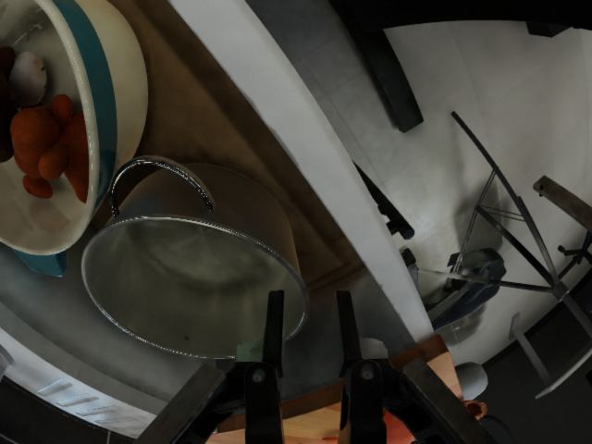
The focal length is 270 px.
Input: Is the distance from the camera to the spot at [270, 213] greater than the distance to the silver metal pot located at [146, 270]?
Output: No.
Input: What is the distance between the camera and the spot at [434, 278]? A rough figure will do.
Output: 1.02 meters.
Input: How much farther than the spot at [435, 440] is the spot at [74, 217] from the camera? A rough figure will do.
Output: 0.03 meters.
